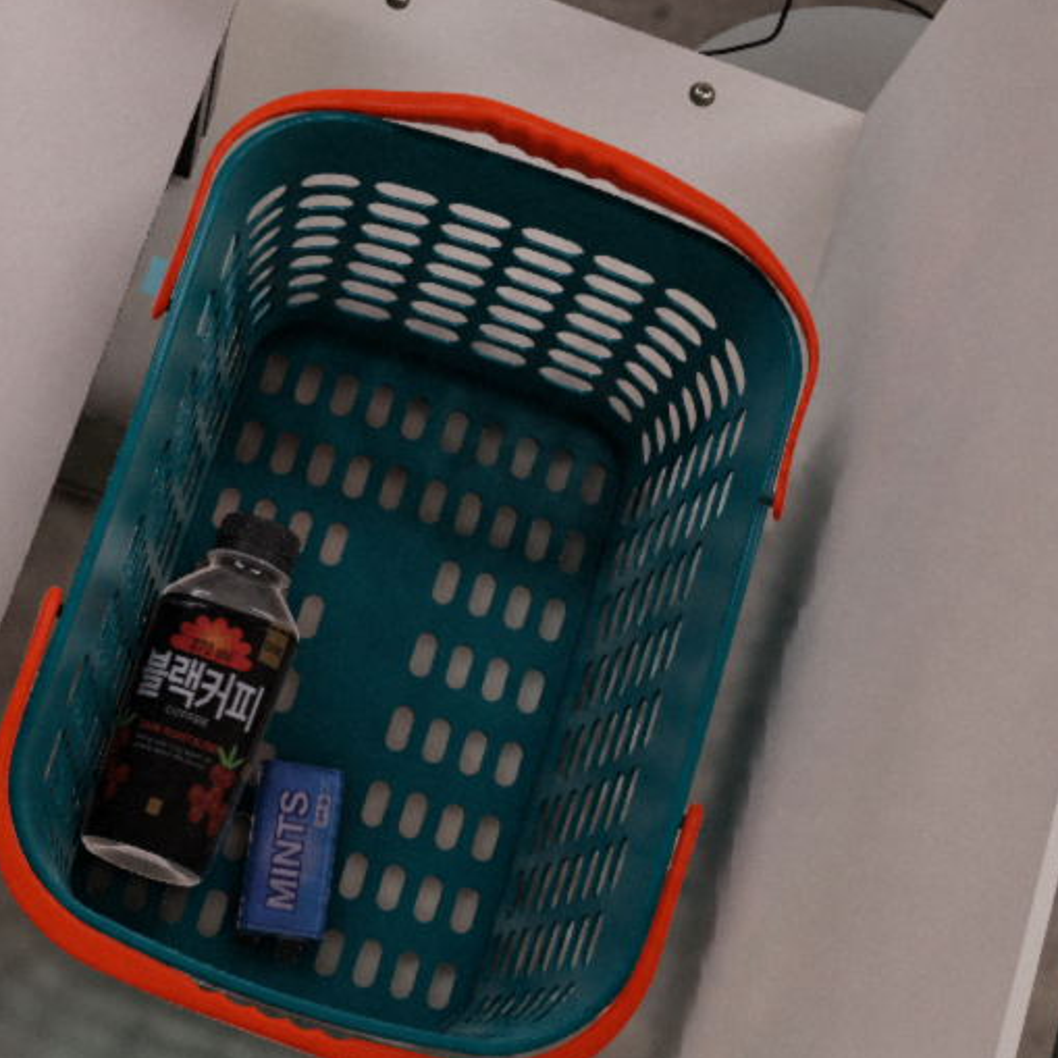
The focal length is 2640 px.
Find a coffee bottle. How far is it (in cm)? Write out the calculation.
Pixel: (167, 761)
Edge pixels: (131, 870), (255, 557)
Apparent size = sqrt((255 - 131)**2 + (870 - 557)**2) = 337 px
Real size ~ 15.1 cm
Distance = focal length * real size / apparent size = 2640 * 15.1 / 337 = 118.3 cm
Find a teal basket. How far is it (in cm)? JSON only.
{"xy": [319, 732], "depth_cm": 123.0}
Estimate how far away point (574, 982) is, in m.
1.06
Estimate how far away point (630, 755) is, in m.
1.11
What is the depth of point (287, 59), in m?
1.32
